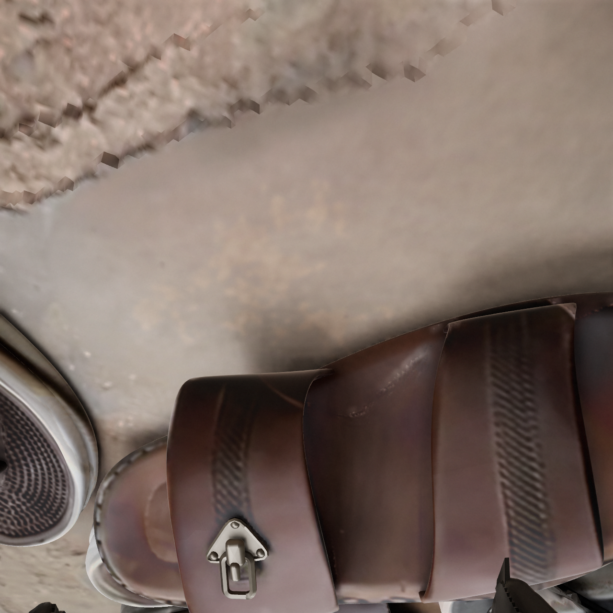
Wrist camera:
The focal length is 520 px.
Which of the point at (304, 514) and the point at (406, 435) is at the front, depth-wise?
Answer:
the point at (304, 514)
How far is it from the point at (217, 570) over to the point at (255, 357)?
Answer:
~10.2 centimetres
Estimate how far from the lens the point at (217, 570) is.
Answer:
~19.3 centimetres
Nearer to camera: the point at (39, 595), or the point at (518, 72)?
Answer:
the point at (518, 72)
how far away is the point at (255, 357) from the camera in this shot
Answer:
~26.6 centimetres
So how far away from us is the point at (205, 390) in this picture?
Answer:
~21.2 centimetres
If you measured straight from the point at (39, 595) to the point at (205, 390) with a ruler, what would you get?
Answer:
~33.6 centimetres
